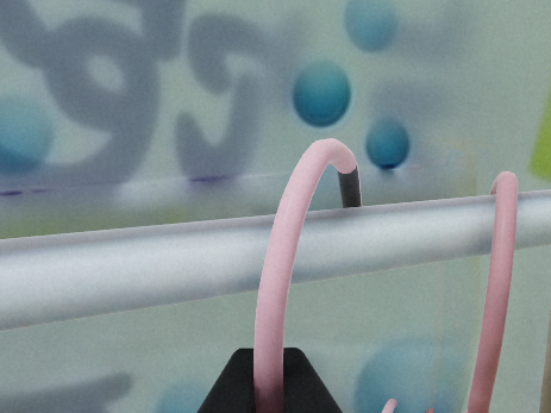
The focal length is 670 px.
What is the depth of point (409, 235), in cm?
12.2
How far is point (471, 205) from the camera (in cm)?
13.4
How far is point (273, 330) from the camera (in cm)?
9.3
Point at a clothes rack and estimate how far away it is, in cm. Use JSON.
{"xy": [44, 277], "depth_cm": 8.9}
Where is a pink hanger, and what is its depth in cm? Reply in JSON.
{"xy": [498, 257], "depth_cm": 12.5}
